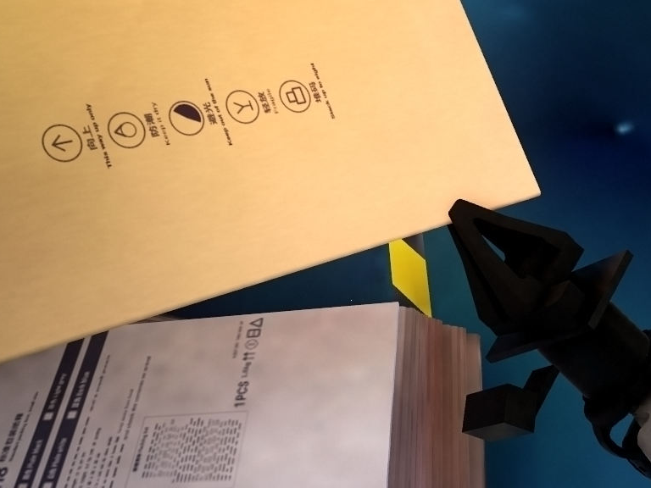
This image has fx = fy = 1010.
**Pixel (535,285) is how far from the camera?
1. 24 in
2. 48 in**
1

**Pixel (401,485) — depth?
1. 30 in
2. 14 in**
1

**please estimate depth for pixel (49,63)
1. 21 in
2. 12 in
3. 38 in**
1

